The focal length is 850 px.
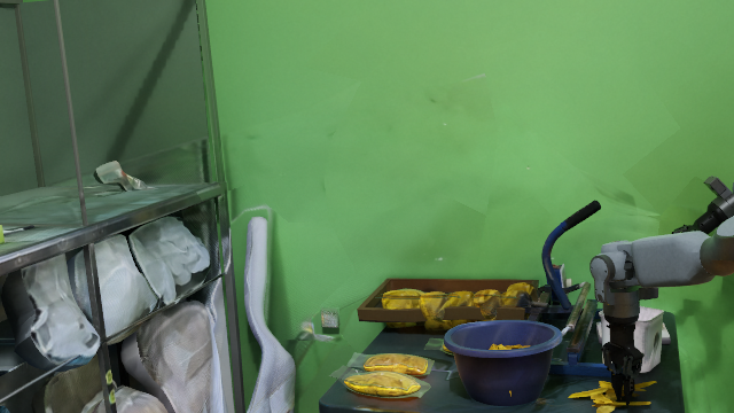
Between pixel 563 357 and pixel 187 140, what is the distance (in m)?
1.483

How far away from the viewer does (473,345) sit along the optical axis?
2.055m

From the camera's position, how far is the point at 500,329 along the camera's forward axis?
2071mm

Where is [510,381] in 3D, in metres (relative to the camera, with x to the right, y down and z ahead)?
(0.316, 0.384, 1.862)

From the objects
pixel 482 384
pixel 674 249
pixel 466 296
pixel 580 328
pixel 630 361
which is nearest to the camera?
pixel 674 249

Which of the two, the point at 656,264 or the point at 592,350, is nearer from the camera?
the point at 656,264

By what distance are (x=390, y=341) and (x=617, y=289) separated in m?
0.783

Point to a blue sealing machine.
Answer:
(548,299)

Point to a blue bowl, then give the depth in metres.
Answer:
(521, 365), 1.850 metres

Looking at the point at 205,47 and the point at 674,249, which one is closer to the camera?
the point at 674,249

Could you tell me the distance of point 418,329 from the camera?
2458 millimetres

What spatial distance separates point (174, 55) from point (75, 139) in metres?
0.762

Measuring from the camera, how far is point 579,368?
2.036 m

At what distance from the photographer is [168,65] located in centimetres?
289.0

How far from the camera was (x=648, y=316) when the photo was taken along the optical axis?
6.924 ft

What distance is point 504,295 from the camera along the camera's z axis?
91.03 inches

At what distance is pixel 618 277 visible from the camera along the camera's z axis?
1.722 meters

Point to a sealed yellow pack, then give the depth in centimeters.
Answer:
[489, 309], 230.5 centimeters

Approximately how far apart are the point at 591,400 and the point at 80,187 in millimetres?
1381

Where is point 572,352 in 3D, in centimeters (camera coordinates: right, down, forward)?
(50.1, 35.6, 206.1)
